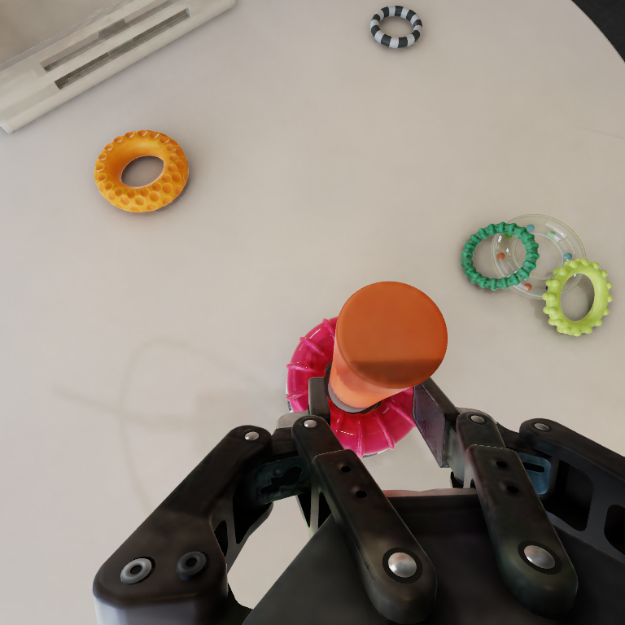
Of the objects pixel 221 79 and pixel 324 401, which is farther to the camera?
pixel 221 79

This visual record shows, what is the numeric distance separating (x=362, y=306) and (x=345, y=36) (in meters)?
0.443

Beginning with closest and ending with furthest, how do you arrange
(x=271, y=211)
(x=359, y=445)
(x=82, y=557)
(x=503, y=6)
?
1. (x=359, y=445)
2. (x=82, y=557)
3. (x=271, y=211)
4. (x=503, y=6)

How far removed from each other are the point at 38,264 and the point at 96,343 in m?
0.101

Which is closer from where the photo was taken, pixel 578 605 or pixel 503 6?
pixel 578 605

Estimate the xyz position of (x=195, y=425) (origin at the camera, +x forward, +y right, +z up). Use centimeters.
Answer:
(30.7, -9.7, -9.3)

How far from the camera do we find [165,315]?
0.335 m

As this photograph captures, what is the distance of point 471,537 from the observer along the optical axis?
0.260 feet

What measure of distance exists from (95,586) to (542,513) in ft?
0.289

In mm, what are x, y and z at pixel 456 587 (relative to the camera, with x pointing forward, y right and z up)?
(68, 27, -51)

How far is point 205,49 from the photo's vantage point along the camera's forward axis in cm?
42.9

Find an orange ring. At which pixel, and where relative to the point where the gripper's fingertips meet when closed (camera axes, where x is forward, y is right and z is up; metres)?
(104, 173), offset (0.181, -0.221, 0.168)

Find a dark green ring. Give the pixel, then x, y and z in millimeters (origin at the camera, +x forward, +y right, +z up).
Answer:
(511, 278), at (321, 172, 29)

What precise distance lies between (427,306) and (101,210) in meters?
0.354

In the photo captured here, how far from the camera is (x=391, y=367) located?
12.8 cm

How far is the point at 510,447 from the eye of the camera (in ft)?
0.383

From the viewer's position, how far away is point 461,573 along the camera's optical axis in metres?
0.071

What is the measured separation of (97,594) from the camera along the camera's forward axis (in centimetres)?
6.6

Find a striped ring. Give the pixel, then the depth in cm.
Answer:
[386, 13], 43.8 cm

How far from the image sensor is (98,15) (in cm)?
37.0
